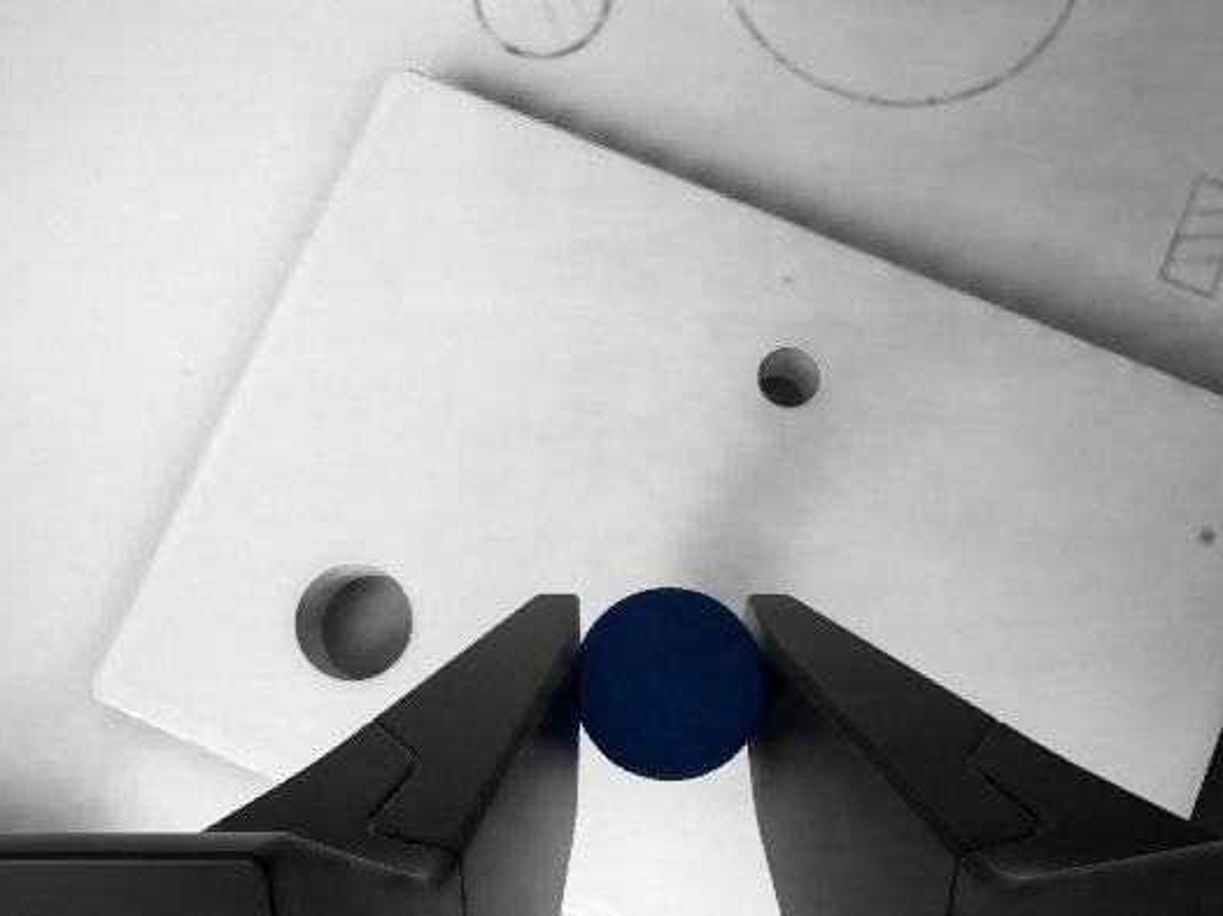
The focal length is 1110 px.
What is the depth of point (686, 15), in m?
0.19
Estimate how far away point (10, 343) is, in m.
0.18
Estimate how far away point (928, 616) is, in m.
0.16
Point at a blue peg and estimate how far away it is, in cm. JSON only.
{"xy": [681, 660], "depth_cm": 9.2}
